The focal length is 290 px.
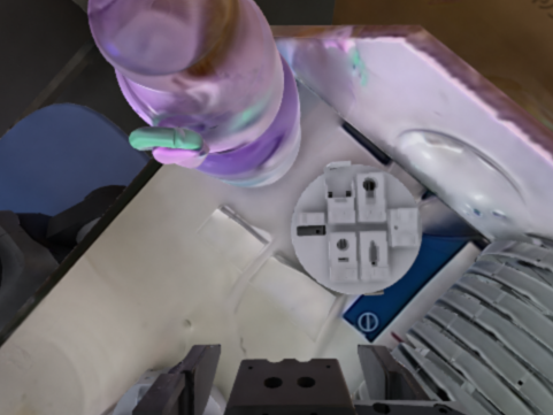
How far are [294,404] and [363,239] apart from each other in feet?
0.536

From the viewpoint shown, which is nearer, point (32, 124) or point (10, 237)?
point (10, 237)

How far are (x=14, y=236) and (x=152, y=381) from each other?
0.250m

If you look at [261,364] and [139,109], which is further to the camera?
[139,109]

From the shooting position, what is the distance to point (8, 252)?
0.342 m

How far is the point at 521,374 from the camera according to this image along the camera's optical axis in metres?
0.153

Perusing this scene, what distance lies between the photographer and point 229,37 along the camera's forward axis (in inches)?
3.87

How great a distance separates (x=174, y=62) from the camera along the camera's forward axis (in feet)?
0.330

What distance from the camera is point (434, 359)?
195 millimetres

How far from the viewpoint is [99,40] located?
101mm

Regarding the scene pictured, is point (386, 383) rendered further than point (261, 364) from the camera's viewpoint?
Yes

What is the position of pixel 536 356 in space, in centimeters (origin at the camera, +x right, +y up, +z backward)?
(14.2, -8.1, -15.2)

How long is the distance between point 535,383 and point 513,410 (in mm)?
19

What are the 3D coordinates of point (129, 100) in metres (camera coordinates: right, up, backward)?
(-0.062, 0.045, -0.127)

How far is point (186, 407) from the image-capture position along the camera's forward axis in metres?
0.129

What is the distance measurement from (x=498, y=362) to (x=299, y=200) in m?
0.162

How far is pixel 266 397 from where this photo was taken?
0.082 meters
